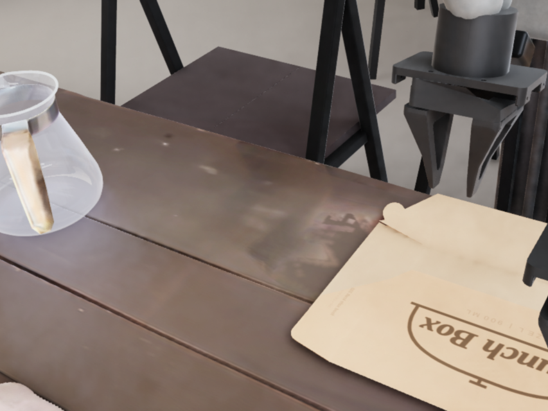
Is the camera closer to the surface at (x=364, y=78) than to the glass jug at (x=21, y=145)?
No

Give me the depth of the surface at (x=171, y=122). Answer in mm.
About 839mm

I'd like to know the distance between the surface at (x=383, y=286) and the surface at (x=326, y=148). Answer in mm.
About 658mm

